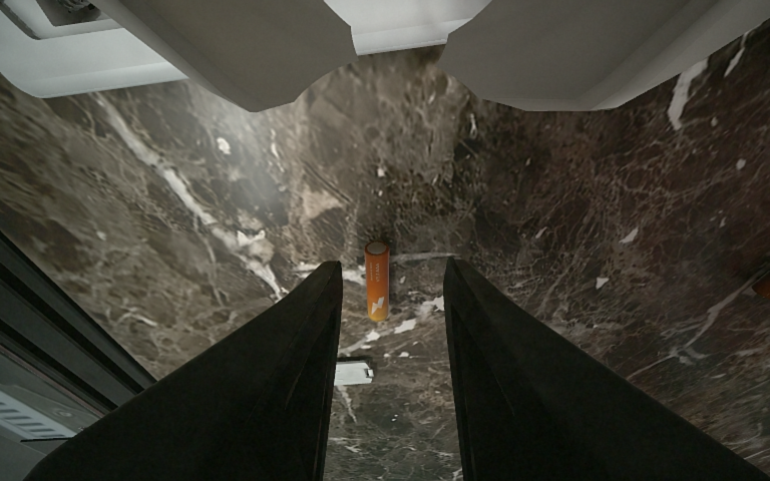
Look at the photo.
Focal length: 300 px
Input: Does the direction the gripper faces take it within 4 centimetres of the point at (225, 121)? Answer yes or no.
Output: no
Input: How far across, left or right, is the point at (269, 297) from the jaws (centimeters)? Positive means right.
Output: -5.8
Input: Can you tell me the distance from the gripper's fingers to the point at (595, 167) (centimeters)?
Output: 8.4
